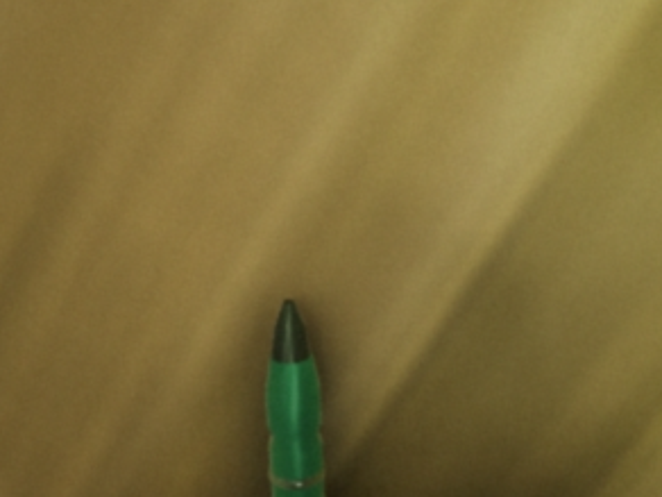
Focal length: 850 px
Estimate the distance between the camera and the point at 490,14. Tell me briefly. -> Estimated at 11.9 cm.
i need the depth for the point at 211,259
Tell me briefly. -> Its depth is about 13.4 cm.
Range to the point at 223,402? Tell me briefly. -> 14.2 cm from the camera.
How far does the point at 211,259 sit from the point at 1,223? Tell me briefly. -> My estimate is 3.2 cm.
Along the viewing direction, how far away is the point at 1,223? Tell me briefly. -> 13.4 cm, roughly.
